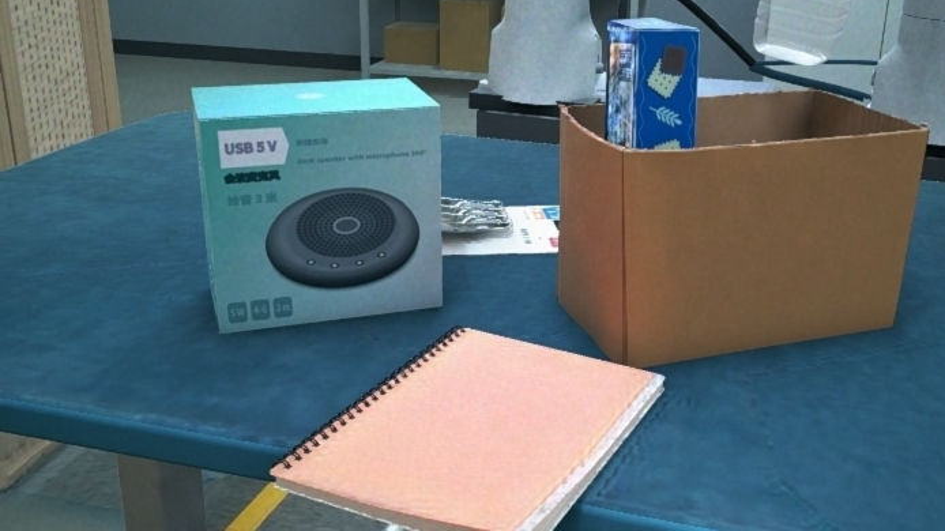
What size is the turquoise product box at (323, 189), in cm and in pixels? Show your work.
Physical size ≈ 17.3 cm
Edge pixels: (313, 81), (336, 319)
Apparent size = sqrt((336 - 313)^2 + (319 - 81)^2) = 239 px
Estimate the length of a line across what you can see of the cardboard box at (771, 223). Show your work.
Physical size ≈ 24.9 cm
Edge pixels: (558, 239), (913, 214)
Apparent size = sqrt((913 - 558)^2 + (239 - 214)^2) = 356 px
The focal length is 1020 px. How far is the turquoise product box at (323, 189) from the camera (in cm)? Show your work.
Distance from the camera = focal length * physical size / apparent size = 1020 * 17.3 / 239 = 73.8 cm
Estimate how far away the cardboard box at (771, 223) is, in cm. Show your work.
Distance from the camera = focal length * physical size / apparent size = 1020 * 24.9 / 356 = 71.3 cm
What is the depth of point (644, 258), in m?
0.653
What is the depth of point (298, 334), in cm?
71.4
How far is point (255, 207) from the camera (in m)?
0.686
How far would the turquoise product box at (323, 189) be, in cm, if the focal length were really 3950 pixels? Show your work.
Distance from the camera = focal length * physical size / apparent size = 3950 * 17.3 / 239 = 285.9 cm
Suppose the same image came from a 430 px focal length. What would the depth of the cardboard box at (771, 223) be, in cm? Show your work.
Distance from the camera = focal length * physical size / apparent size = 430 * 24.9 / 356 = 30.1 cm
